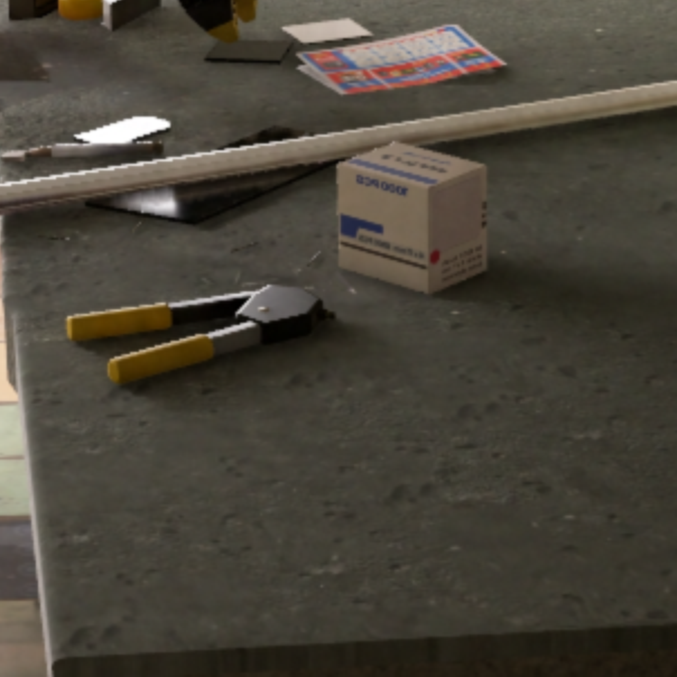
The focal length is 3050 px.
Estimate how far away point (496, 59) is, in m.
3.596
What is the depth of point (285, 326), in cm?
280.9
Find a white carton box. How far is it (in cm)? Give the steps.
Position in the image: (411, 232)
Edge pixels: (338, 217), (485, 217)
Size in pixels = 485 - 338 = 147 px
Physical size ~ 14.2 cm
Depth = focal length * physical size / size in pixels = 3050 * 14.2 / 147 = 294.6 cm
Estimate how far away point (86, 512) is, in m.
2.487
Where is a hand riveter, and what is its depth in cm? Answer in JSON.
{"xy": [265, 319], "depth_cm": 281.1}
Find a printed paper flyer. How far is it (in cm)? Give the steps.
Position in the image: (427, 59)
Edge pixels: (309, 75), (481, 46)
Size in pixels = sqrt((481 - 309)**2 + (75 - 46)**2) = 174 px
Physical size ~ 21.5 cm
Depth = focal length * physical size / size in pixels = 3050 * 21.5 / 174 = 376.9 cm
